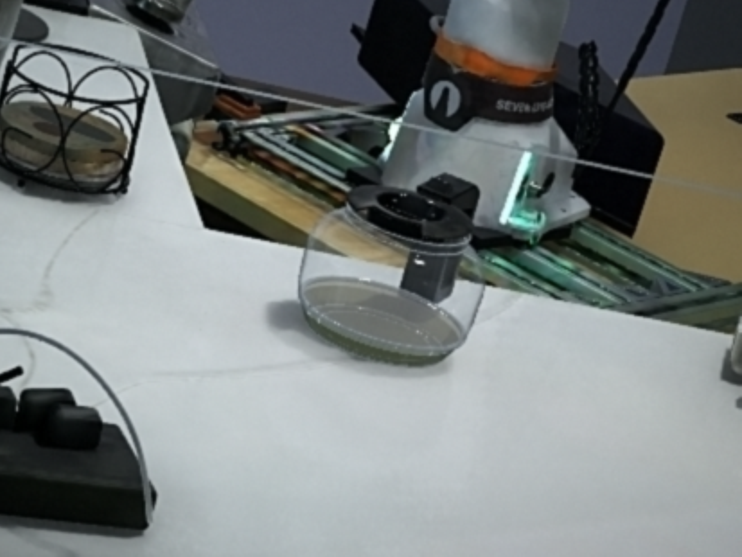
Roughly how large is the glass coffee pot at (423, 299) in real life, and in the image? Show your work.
Actual span ~ 12.8 cm
Edges: (298, 279), (482, 267)
Span in pixels = sqrt((482 - 298)**2 + (279 - 267)**2) = 184 px
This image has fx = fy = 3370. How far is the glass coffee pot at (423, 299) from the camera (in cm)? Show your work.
Depth = focal length * actual span / span in pixels = 3370 * 12.8 / 184 = 234.4 cm
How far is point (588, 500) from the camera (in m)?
2.184
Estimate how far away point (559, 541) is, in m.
2.107
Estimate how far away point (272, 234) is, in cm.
321.5
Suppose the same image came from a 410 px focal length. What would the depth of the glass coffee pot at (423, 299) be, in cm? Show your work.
Depth = focal length * actual span / span in pixels = 410 * 12.8 / 184 = 28.5 cm
